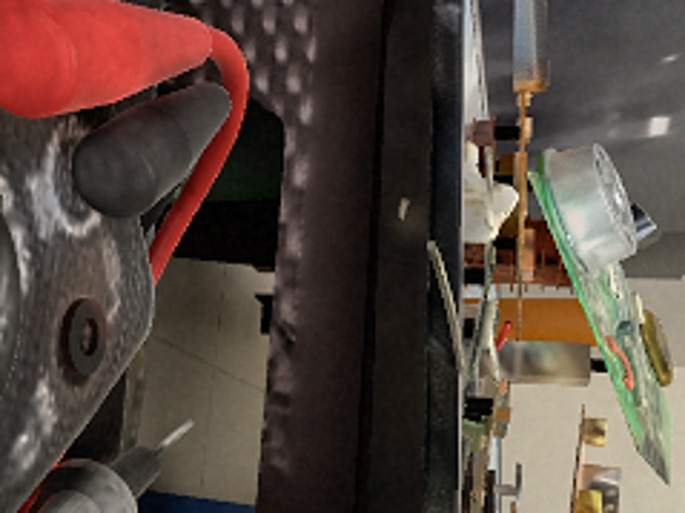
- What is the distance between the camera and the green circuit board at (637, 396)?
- 53.0cm.
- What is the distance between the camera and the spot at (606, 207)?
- 48.8cm.
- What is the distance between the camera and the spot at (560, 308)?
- 68.3cm.
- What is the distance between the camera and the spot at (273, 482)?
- 50.1cm.
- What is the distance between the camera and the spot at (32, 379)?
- 8.9cm.
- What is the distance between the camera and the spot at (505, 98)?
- 78.2cm.
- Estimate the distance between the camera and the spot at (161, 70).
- 9.3cm.
